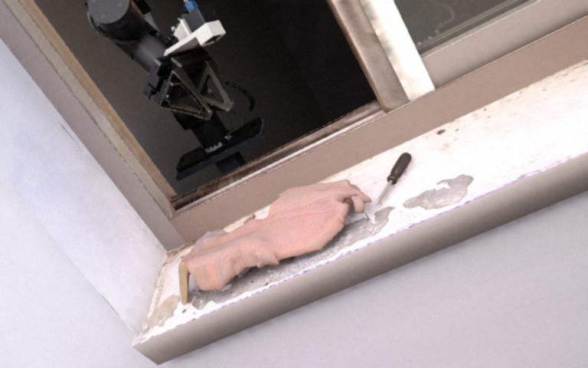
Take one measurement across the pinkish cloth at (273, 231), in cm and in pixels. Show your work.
Physical size ~ 27.0 cm
Opposite edges: (178, 270), (365, 194)
Size in the image = sqrt((365 - 178)**2 + (270 - 194)**2) = 202 px
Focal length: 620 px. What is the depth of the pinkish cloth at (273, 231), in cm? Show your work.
Depth = focal length * physical size / size in the image = 620 * 27.0 / 202 = 82.9 cm
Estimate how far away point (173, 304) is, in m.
0.860
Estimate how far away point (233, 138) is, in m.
1.269
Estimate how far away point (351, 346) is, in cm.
86.5
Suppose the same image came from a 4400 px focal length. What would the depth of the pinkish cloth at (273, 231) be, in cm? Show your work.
Depth = focal length * physical size / size in the image = 4400 * 27.0 / 202 = 588.1 cm
